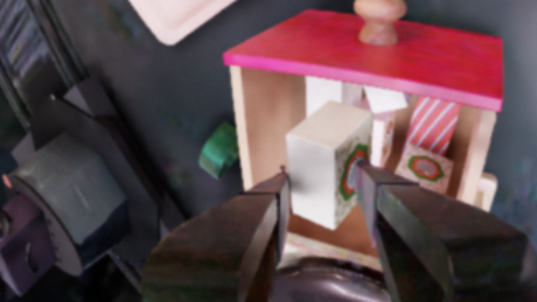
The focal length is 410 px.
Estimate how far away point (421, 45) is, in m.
0.176
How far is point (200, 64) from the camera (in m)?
0.299
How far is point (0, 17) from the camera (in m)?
0.376
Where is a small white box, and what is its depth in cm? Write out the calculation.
Pixel: (314, 198)
Endpoints: (304, 217), (344, 104)
Apparent size = √((344 − 304)² + (217 − 104)²) = 120 px
True size ≈ 4.5 cm
Depth = focal length × true size / apparent size = 410 × 4.5 / 120 = 15.4 cm
